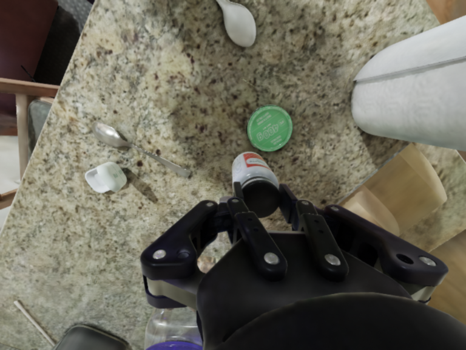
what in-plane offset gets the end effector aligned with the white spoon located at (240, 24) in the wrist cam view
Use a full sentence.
To line the gripper up with the white spoon located at (240, 24), it should move 0.5 inches left and 7.2 inches up.
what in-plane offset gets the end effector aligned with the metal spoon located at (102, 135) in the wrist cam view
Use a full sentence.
To line the gripper up with the metal spoon located at (102, 135), it should move 9.0 inches left and 1.6 inches up.
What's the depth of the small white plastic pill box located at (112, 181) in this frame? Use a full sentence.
From the viewpoint of this photo, the small white plastic pill box is 9.6 inches away.
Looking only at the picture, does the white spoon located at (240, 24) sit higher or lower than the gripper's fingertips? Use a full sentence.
The white spoon located at (240, 24) is higher in the picture.
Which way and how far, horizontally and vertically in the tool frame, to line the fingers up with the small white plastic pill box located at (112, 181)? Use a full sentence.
The sideways and vertical offset from the gripper's axis to the small white plastic pill box located at (112, 181) is 7.8 inches left and 0.7 inches down.
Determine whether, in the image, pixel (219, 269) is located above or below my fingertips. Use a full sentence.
Pixel (219, 269) appears below the fingertips in the image.
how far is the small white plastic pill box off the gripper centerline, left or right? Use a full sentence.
Measured sideways from the fingers, the position of the small white plastic pill box is 7.8 inches left.
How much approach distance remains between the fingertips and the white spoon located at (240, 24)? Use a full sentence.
Only counting the approach direction, the white spoon located at (240, 24) is forward of the fingertip plane by 4.7 inches.
